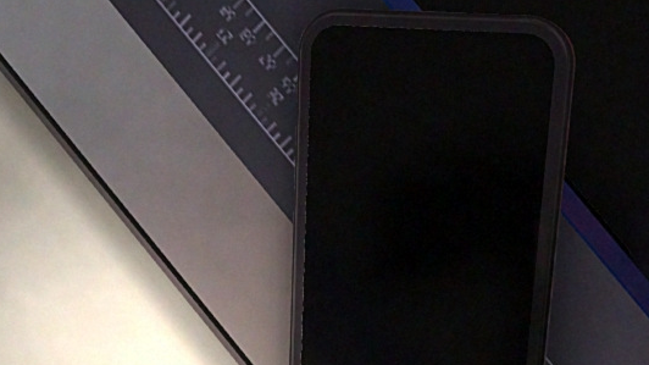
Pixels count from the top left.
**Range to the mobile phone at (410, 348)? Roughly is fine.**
10 inches

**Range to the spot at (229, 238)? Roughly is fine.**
11 inches

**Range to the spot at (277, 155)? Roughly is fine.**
10 inches

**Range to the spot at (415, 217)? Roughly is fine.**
9 inches

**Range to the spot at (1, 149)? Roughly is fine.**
12 inches

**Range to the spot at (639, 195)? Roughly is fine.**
37 inches

